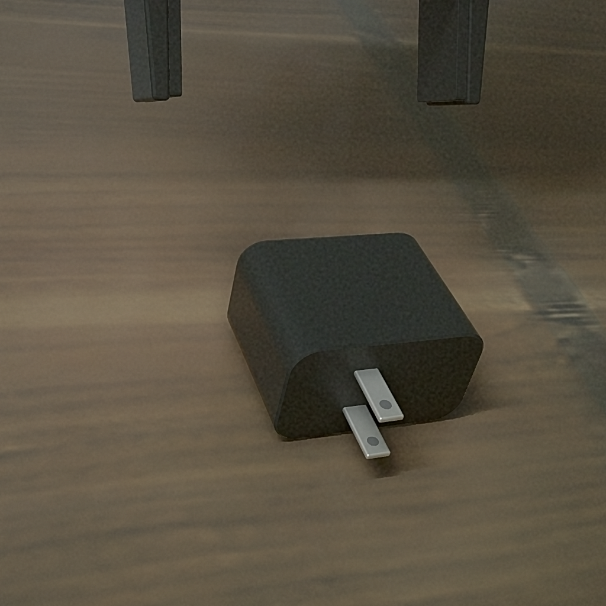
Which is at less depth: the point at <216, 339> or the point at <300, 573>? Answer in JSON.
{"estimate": "point at <300, 573>"}
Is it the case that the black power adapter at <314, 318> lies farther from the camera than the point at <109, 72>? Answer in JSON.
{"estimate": false}
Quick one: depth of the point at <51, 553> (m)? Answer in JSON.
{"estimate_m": 0.222}
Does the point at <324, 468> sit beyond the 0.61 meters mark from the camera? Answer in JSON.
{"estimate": false}
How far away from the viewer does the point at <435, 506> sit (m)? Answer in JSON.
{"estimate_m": 0.253}
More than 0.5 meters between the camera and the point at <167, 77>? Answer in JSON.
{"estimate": false}
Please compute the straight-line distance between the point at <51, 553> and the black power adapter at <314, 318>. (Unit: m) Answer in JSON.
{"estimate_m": 0.080}
